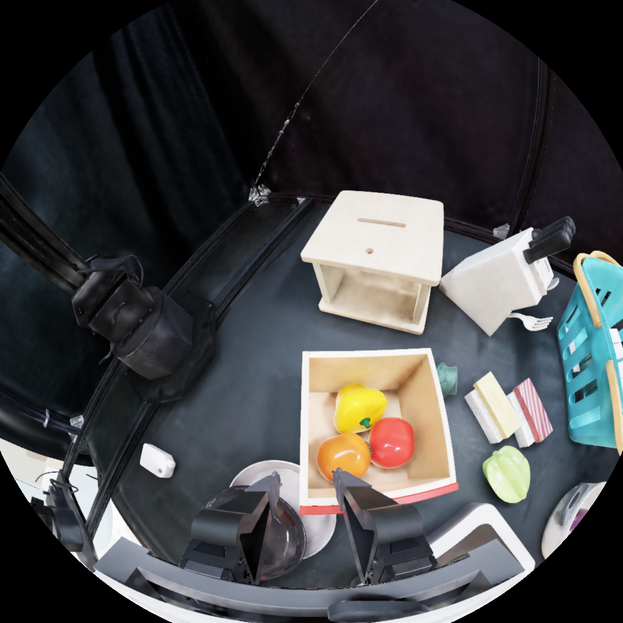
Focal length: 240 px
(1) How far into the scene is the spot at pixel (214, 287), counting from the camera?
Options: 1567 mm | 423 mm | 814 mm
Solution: 423 mm
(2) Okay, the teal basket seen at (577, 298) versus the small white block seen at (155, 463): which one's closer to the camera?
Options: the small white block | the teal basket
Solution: the teal basket
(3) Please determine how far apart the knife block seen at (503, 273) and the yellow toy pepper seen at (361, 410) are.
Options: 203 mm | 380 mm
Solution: 203 mm
